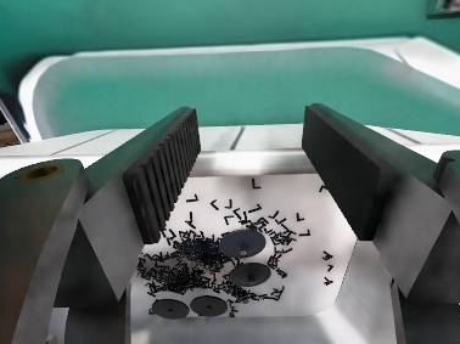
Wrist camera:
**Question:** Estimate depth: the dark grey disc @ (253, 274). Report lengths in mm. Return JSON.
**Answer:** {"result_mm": 329}

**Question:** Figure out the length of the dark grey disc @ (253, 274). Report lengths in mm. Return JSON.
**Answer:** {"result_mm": 63}

